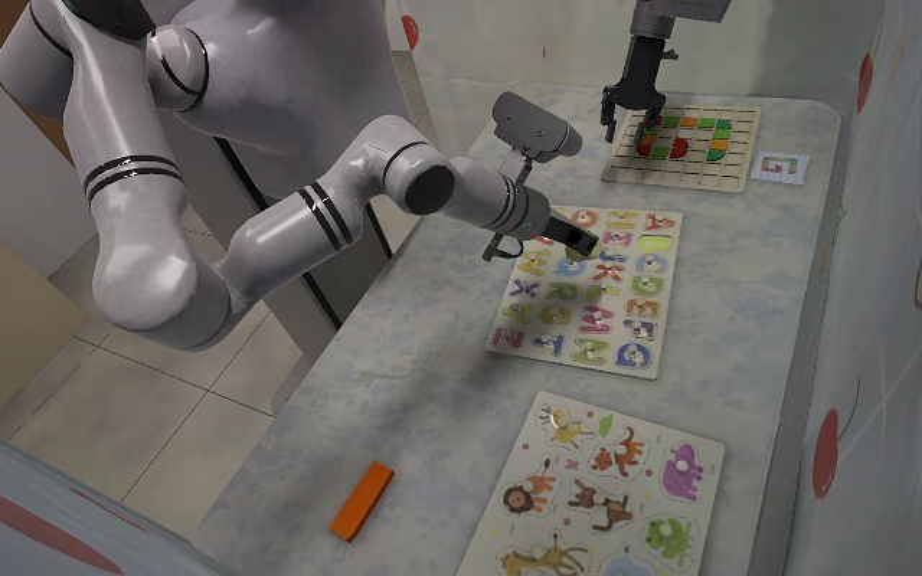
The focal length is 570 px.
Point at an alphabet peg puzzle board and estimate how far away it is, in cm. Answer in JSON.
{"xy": [647, 242], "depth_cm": 84.5}
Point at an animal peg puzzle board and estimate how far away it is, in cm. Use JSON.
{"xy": [520, 462], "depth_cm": 66.5}
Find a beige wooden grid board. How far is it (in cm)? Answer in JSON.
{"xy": [689, 169], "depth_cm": 92.8}
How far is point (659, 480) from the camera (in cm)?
62.0
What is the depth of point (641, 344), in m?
0.731
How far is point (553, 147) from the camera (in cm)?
52.9
